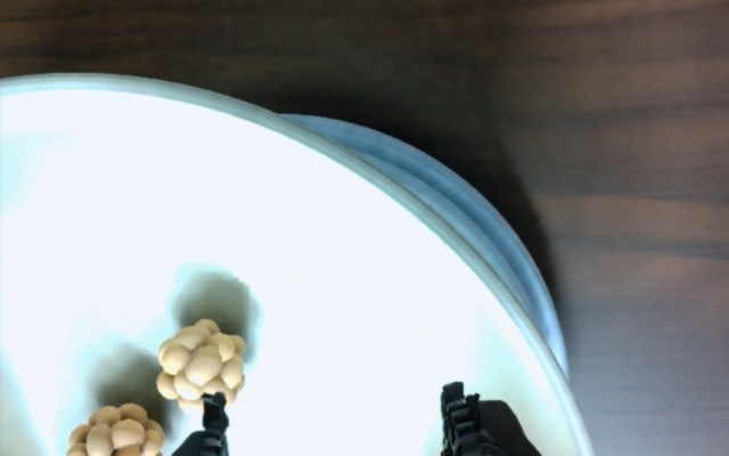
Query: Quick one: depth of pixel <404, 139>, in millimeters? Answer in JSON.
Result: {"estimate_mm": 223}
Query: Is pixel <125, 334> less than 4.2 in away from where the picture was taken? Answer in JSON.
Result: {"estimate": false}
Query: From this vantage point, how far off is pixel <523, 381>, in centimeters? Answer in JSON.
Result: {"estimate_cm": 16.4}
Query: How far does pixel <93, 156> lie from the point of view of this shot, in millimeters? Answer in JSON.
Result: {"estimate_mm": 179}
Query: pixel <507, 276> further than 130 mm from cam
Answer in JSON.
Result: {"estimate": true}
